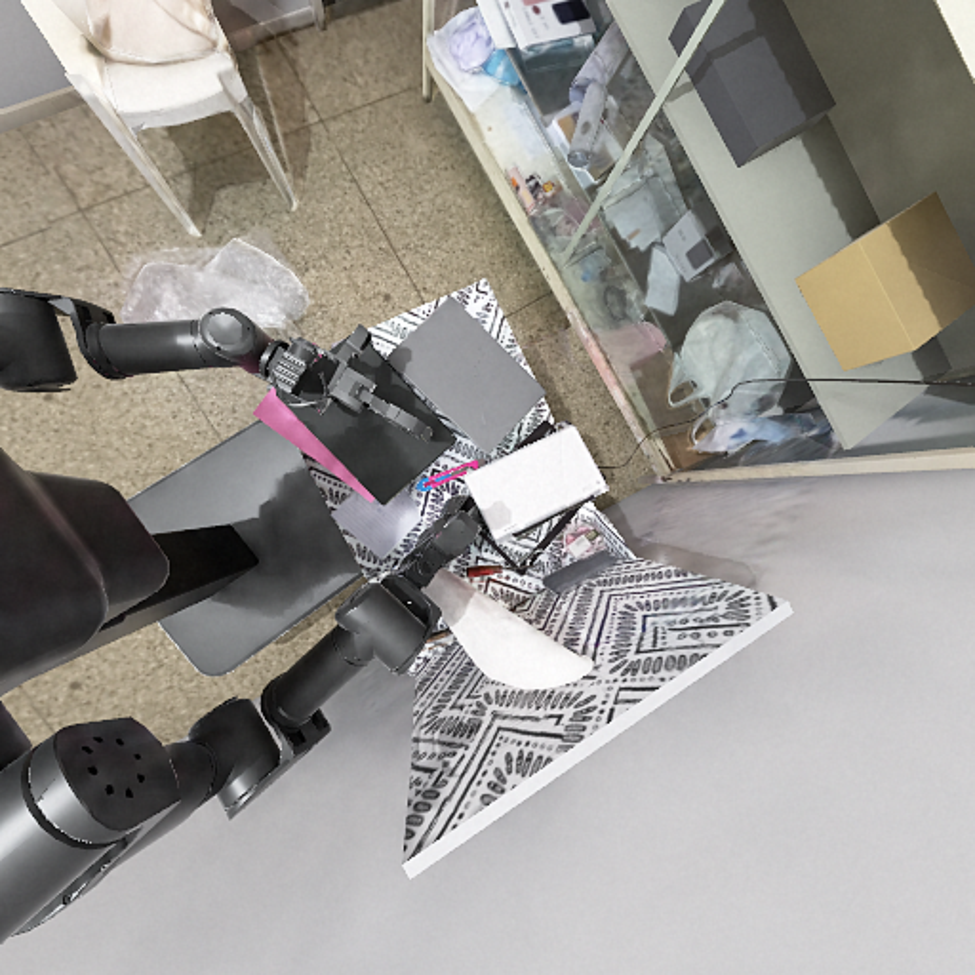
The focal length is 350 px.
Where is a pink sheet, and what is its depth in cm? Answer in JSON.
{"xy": [273, 416], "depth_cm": 74.7}
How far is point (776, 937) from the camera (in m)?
0.260
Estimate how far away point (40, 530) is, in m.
0.318
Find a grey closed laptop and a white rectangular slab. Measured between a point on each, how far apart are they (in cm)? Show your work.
Grey closed laptop: at (496, 393), depth ≈ 83.4 cm
White rectangular slab: at (515, 497), depth ≈ 83.3 cm
Difference in the image plane ≈ 25.6 cm
Depth difference = 83.4 − 83.3 = 0.1 cm
Distance = √(difference in the image plane² + depth difference²) = √(25.6² + 0.1²) = 25.6 cm
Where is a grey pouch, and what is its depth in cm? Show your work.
Location: (560, 581)
Opposite edges: (546, 587), (612, 554)
Size in the image = √((612 − 546)² + (587 − 554)²) = 74 px
Physical size ≈ 17.6 cm
Depth = focal length × physical size / size in the image = 350 × 17.6 / 74 = 83.2 cm
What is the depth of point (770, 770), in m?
0.361
